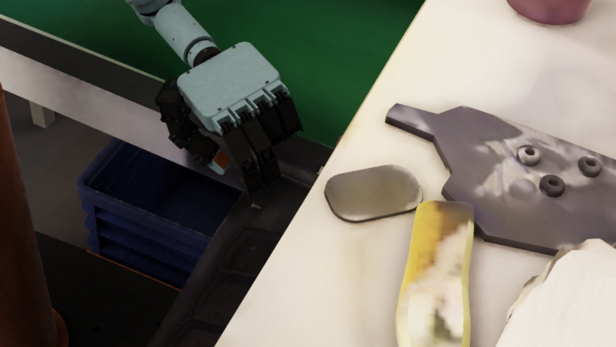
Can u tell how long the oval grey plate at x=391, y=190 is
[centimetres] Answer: 5.4 cm
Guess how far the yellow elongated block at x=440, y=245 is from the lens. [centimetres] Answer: 46.2 cm
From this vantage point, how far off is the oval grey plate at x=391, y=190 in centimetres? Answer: 50.2 cm
